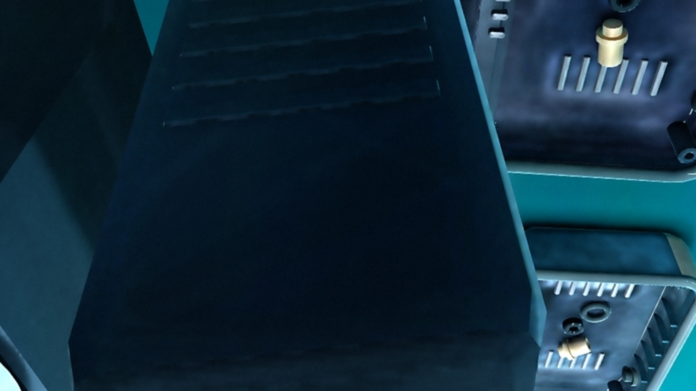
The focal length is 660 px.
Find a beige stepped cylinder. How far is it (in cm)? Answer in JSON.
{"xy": [609, 34], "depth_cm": 16.8}
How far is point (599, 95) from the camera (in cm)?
18.7
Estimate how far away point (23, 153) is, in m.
0.309
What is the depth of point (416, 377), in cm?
3.7
